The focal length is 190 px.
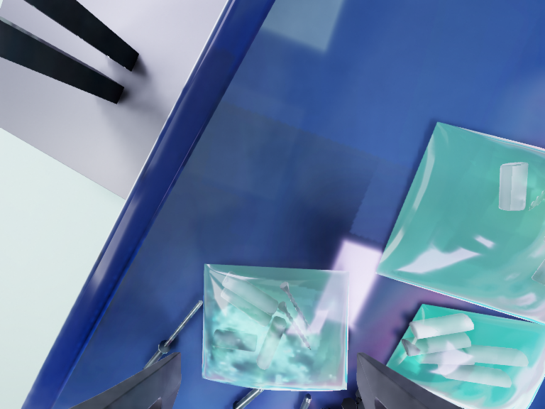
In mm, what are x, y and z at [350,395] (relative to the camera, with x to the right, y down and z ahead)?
(39, 95, 97)

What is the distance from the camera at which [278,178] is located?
0.08 metres

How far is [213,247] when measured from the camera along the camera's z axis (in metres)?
0.08

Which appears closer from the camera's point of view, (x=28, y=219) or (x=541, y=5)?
(x=541, y=5)

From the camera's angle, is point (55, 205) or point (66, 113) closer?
point (66, 113)

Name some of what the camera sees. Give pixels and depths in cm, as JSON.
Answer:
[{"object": "metal rivet", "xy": [167, 347], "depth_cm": 8.9}, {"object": "green bag", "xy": [246, 305], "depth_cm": 7.6}]

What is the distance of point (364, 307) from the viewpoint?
0.09 meters

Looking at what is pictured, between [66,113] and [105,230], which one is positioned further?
[105,230]

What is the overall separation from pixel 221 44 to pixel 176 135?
0.117 ft

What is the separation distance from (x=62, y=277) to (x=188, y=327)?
1268 mm

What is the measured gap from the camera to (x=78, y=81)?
0.42 m

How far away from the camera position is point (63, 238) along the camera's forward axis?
866mm

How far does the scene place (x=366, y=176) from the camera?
0.08m

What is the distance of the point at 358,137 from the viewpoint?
7.4 centimetres

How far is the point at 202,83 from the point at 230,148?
0.081 ft

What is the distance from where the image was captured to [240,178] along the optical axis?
7.7 cm

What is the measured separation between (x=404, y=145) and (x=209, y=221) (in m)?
0.08

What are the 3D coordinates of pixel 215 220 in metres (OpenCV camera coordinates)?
(-0.024, 0.007, 0.081)
